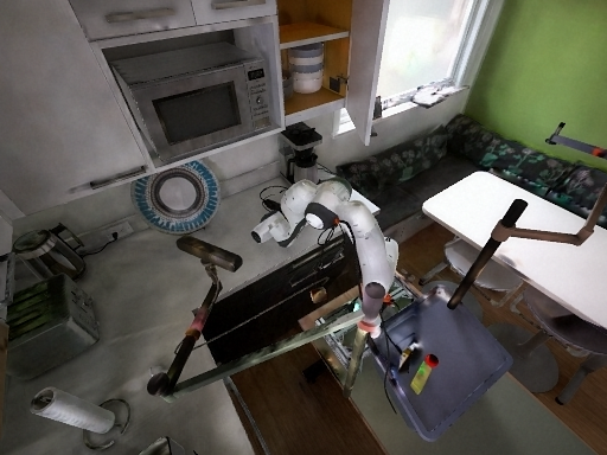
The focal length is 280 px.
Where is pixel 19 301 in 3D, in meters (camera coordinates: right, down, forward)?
(-1.025, 0.268, 1.022)

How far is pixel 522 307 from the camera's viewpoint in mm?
2163

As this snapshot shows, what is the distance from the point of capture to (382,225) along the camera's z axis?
2.076 metres

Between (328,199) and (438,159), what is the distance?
82.78 inches

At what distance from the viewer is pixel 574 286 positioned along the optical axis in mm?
1444

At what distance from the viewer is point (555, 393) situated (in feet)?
5.737

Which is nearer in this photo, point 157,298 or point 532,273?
point 157,298

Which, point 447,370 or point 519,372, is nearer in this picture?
point 447,370

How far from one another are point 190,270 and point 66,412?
67.2 cm

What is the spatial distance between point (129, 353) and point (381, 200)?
6.204ft

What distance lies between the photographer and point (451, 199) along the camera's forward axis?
193.9 cm

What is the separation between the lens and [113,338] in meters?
1.124

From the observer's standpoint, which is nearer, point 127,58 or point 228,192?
point 127,58

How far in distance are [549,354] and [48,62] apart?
2892mm

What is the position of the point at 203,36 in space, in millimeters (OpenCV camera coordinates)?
(-428, -817, 1208)

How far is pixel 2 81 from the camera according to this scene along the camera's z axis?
709 millimetres

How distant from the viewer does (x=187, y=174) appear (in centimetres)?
147.6
